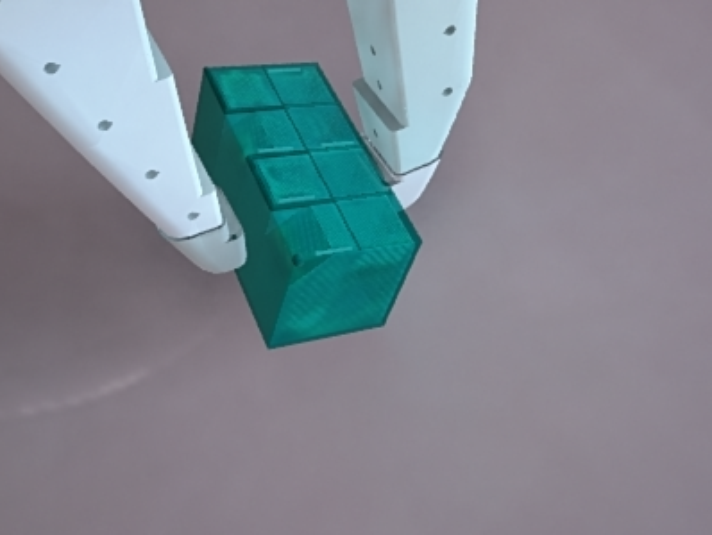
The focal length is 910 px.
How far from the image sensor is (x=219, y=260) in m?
0.130

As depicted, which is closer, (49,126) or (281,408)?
(281,408)

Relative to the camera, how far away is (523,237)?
0.525 feet

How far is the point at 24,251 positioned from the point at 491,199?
0.082m

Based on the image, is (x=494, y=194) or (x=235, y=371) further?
(x=494, y=194)

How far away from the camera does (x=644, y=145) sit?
17.3 cm

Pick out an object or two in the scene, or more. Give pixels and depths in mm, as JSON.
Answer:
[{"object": "teal brick", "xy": [331, 229], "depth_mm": 124}]

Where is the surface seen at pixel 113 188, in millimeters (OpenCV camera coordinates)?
(-44, -14, 165)

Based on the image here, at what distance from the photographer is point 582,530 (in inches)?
5.12

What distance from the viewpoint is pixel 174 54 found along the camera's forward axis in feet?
0.610

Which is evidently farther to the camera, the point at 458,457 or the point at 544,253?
the point at 544,253

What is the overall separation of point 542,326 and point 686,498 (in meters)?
0.034

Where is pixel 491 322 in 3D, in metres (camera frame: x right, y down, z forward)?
(0.022, 0.009, 0.150)

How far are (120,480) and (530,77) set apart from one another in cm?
11.0

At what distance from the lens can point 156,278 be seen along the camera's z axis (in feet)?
0.506

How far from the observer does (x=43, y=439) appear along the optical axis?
137 mm

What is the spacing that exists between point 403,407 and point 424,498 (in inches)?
0.58

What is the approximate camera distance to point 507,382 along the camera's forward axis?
144 mm
